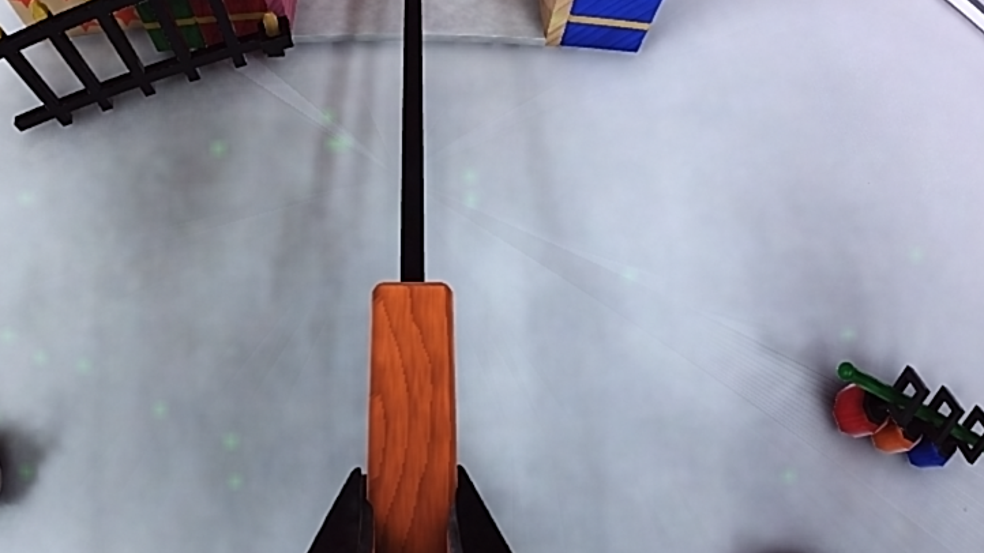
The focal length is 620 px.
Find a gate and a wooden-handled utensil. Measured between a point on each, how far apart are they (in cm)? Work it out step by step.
Gate: pixel (166, 21), depth ≈ 16.1 cm
Wooden-handled utensil: pixel (423, 451), depth ≈ 9.2 cm
Gap in the image plane ≈ 13.0 cm
Depth gap = 16.1 − 9.2 = 6.9 cm
Total distance = √(gap in the image plane² + depth gap²) = √(13.0² + 6.9²) = 14.7 cm
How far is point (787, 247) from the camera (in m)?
0.181
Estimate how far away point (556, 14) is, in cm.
18.6
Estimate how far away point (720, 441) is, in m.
0.162
